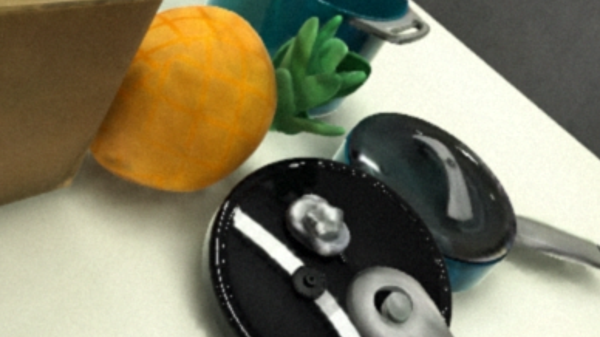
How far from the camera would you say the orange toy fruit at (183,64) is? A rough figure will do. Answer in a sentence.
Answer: The orange toy fruit at (183,64) is at a depth of 0.34 m.
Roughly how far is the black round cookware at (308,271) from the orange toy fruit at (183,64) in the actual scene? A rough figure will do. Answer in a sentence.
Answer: The Euclidean distance from the black round cookware at (308,271) to the orange toy fruit at (183,64) measures 0.11 m.
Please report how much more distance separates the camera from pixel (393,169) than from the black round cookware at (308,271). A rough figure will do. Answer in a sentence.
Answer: Along the optical axis, pixel (393,169) lies beyond the black round cookware at (308,271) by 0.10 m.
